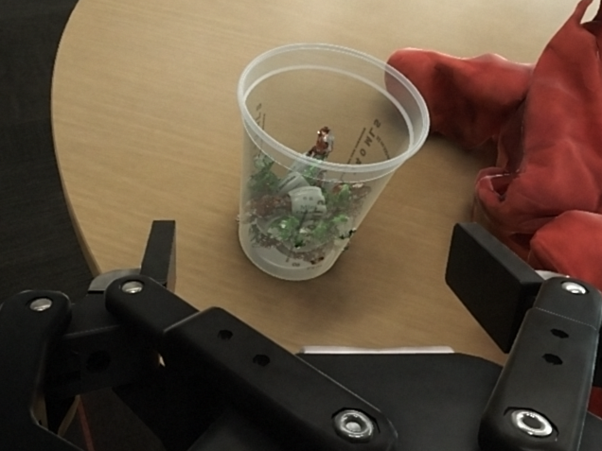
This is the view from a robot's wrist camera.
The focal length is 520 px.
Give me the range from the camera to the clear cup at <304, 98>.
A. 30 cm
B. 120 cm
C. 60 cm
A.
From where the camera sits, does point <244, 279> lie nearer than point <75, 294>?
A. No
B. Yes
B.
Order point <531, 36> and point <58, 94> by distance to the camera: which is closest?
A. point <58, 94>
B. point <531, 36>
A.
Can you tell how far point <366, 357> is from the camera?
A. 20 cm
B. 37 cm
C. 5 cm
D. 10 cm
D.
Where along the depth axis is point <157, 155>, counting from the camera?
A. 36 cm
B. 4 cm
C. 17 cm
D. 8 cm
A.
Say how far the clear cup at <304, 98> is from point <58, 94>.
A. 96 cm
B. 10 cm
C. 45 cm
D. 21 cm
D.
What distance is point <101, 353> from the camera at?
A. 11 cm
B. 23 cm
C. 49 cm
A.
